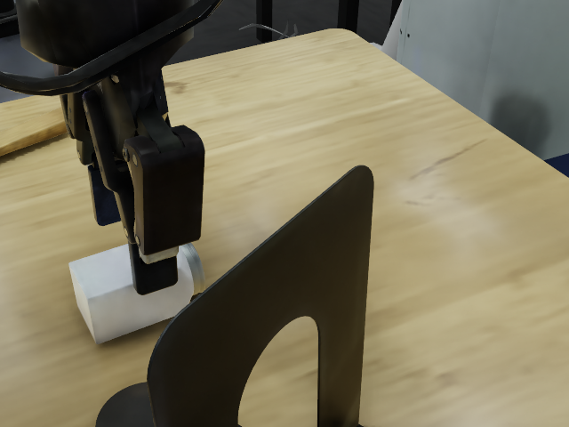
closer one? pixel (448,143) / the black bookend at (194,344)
The black bookend at (194,344) sits closer.
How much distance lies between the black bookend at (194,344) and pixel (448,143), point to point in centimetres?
~39.2 cm
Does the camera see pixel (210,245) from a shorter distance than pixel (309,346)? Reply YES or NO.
NO
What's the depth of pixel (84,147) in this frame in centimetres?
Its depth is about 38.6 cm.
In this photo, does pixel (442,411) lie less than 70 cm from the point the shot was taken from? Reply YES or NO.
YES
